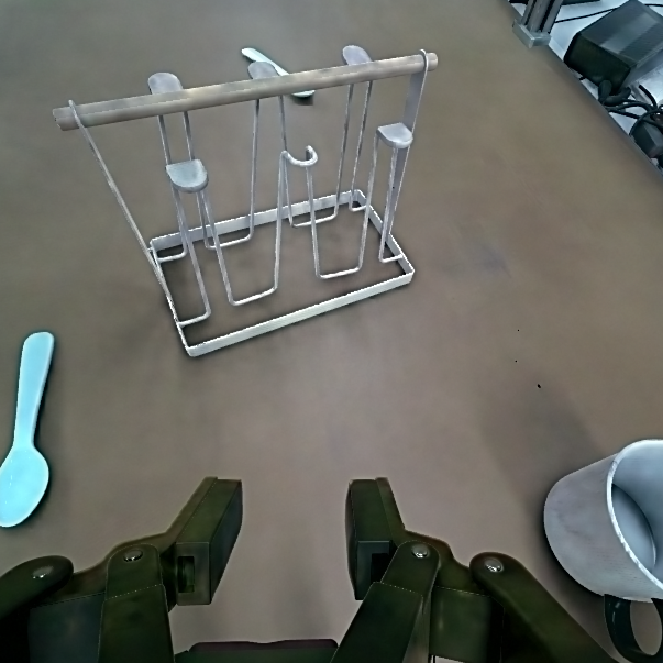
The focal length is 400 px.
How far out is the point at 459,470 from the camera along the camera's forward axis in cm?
30.9

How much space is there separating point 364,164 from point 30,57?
477mm

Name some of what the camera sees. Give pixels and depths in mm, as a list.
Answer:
- blue spoon [19, 474]: 294 mm
- white cup rack [164, 87]: 288 mm
- power supply [589, 53]: 670 mm

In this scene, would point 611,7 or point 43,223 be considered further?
point 611,7

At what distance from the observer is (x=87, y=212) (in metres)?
0.440

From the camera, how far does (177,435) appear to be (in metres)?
0.317

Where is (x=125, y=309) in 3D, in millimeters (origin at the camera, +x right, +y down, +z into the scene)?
(-185, -18, 378)

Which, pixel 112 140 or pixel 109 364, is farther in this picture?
pixel 112 140

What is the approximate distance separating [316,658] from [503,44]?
2.934 feet

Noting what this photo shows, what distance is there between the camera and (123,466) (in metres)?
0.303

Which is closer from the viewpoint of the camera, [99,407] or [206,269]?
[99,407]

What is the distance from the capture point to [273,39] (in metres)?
0.661

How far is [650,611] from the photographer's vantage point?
259mm

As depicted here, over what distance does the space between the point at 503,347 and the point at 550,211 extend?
0.220 meters

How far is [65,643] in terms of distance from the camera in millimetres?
93

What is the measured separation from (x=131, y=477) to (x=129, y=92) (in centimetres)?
50.4

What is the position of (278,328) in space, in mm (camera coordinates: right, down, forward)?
(-47, -1, 375)

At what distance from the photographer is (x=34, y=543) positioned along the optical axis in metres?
0.273
